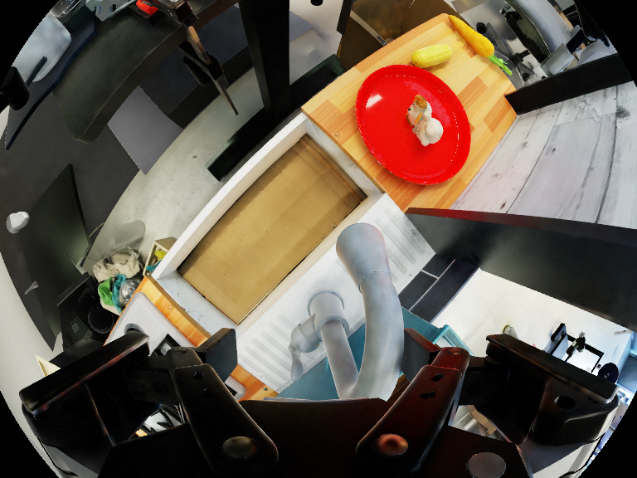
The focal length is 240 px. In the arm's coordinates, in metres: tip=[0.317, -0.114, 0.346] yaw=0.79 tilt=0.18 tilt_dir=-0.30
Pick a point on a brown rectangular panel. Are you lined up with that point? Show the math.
Brown rectangular panel: pixel (245, 251)
Going straight down, the gripper lands at: (303, 256)
Gap right in the image ≈ -0.098 m
Gap up in the image ≈ 0.011 m
Image right, in the arm's axes = (cos(yaw), sin(yaw)) = (cos(0.79), sin(0.79)) = (0.704, 0.710)
Image up, in the arm's axes = (-sin(yaw), cos(yaw)) = (-0.710, 0.704)
Move = gap right * image right + gap up * image up = -0.098 * (0.704, 0.710) + 0.011 * (-0.710, 0.704) = (-0.077, -0.062) m
Goal = tip + move = (0.317, -0.114) + (-0.077, -0.062) = (0.240, -0.176) m
Distance to move = sqrt((-0.077)^2 + (-0.062)^2) = 0.099 m
Lined up (within 0.02 m)? 0.099 >= 0.02, so no
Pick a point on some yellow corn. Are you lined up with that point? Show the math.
Yellow corn: pixel (419, 60)
Going straight down, the gripper lands at: (303, 256)
Gap right in the image ≈ 0.163 m
Gap up in the image ≈ 0.305 m
Image right, in the arm's axes = (cos(yaw), sin(yaw)) = (cos(0.79), sin(0.79)) = (0.704, 0.710)
Image up, in the arm's axes = (-sin(yaw), cos(yaw)) = (-0.710, 0.704)
Move = gap right * image right + gap up * image up = 0.163 * (0.704, 0.710) + 0.305 * (-0.710, 0.704) = (-0.102, 0.330) m
Goal = tip + move = (0.317, -0.114) + (-0.102, 0.330) = (0.215, 0.216) m
Distance to move = sqrt((-0.102)^2 + 0.330^2) = 0.345 m
Lined up (within 0.02 m)? 0.345 >= 0.02, so no
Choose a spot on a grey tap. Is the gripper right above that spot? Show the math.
Grey tap: pixel (367, 251)
Going straight down, the gripper lands at: (303, 256)
Gap right in the image ≈ 0.032 m
Gap up in the image ≈ 0.047 m
Image right, in the arm's axes = (cos(yaw), sin(yaw)) = (cos(0.79), sin(0.79)) = (0.704, 0.710)
Image up, in the arm's axes = (-sin(yaw), cos(yaw)) = (-0.710, 0.704)
Move = gap right * image right + gap up * image up = 0.032 * (0.704, 0.710) + 0.047 * (-0.710, 0.704) = (-0.011, 0.056) m
Goal = tip + move = (0.317, -0.114) + (-0.011, 0.056) = (0.306, -0.058) m
Distance to move = sqrt((-0.011)^2 + 0.056^2) = 0.057 m
Lined up (within 0.02 m)? 0.057 >= 0.02, so no
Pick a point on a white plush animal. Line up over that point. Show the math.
White plush animal: pixel (430, 127)
Going straight down, the gripper lands at: (303, 256)
Gap right in the image ≈ 0.146 m
Gap up in the image ≈ 0.178 m
Image right, in the arm's axes = (cos(yaw), sin(yaw)) = (cos(0.79), sin(0.79)) = (0.704, 0.710)
Image up, in the arm's axes = (-sin(yaw), cos(yaw)) = (-0.710, 0.704)
Move = gap right * image right + gap up * image up = 0.146 * (0.704, 0.710) + 0.178 * (-0.710, 0.704) = (-0.024, 0.229) m
Goal = tip + move = (0.317, -0.114) + (-0.024, 0.229) = (0.293, 0.115) m
Distance to move = sqrt((-0.024)^2 + 0.229^2) = 0.230 m
Already lined up (within 0.02 m)? 0.230 >= 0.02, so no
